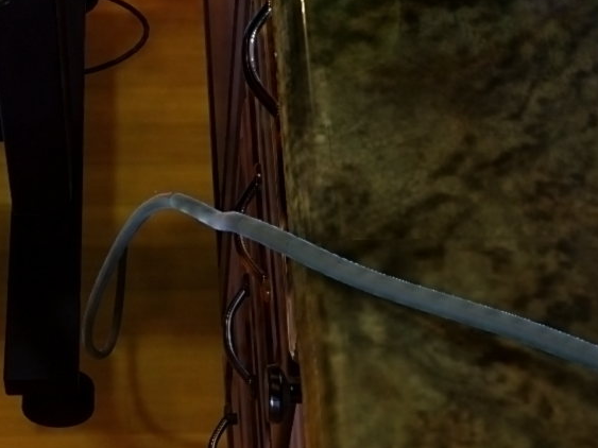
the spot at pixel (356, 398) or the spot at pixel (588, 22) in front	spot at pixel (356, 398)
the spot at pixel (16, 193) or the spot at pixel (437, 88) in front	spot at pixel (437, 88)
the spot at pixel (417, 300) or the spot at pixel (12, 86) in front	spot at pixel (417, 300)
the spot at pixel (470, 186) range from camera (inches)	27.8
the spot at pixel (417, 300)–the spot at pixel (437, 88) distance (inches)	5.3
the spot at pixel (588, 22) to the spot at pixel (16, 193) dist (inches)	35.6
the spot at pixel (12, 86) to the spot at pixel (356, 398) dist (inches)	33.6
